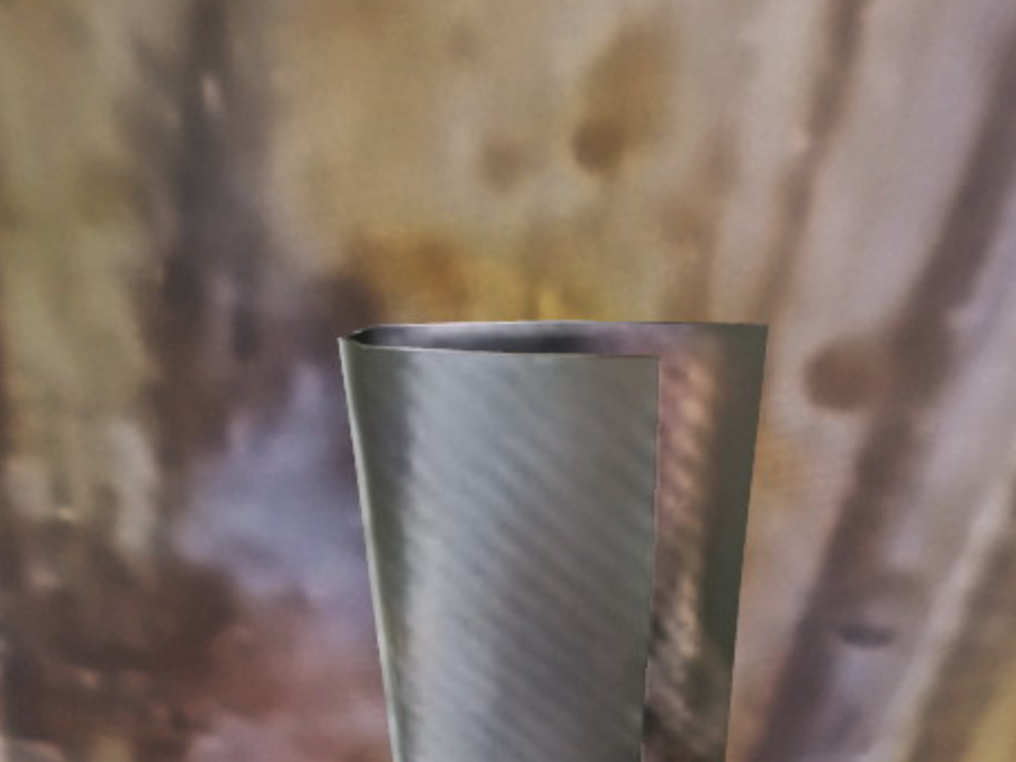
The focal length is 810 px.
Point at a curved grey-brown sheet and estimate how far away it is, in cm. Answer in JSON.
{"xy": [624, 584], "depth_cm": 8.5}
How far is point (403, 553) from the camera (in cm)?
8.6
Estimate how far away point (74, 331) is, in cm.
14.2
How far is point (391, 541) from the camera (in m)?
0.086
